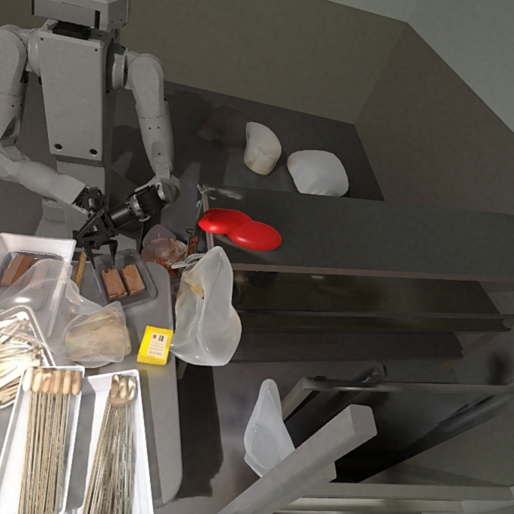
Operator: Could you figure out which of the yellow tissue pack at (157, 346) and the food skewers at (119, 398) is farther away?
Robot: The yellow tissue pack.
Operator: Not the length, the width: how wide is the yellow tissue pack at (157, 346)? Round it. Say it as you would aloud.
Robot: Nine centimetres.
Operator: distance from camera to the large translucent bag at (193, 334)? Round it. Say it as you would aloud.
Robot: One hundred twenty centimetres.
